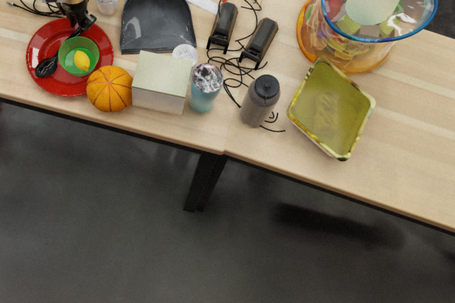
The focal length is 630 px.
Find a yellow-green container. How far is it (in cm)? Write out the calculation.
Position in the image: (338, 132)
Opposite edges: (300, 84), (361, 134)
Size in the image = sqrt((361 - 300)^2 + (134 - 84)^2) = 79 px
Actual size: about 22.2 cm
Distance = focal length * actual size / size in the image = 630 * 22.2 / 79 = 177.0 cm
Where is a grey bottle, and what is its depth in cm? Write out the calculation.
Position in the image: (262, 97)
Opposite edges: (246, 93), (274, 107)
Size in the image = sqrt((274 - 246)^2 + (107 - 93)^2) = 31 px
Actual size: about 8.7 cm
Distance = focal length * actual size / size in the image = 630 * 8.7 / 31 = 176.8 cm
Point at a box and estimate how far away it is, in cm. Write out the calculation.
Position in the image: (157, 70)
Opposite edges: (133, 76), (187, 88)
Size in the image = sqrt((187 - 133)^2 + (88 - 76)^2) = 55 px
Actual size: about 15.0 cm
Distance = focal length * actual size / size in the image = 630 * 15.0 / 55 = 171.8 cm
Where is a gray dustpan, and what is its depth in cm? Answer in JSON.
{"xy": [146, 14], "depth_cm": 195.2}
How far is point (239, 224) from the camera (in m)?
2.740
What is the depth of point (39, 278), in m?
2.638
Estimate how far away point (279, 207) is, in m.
2.771
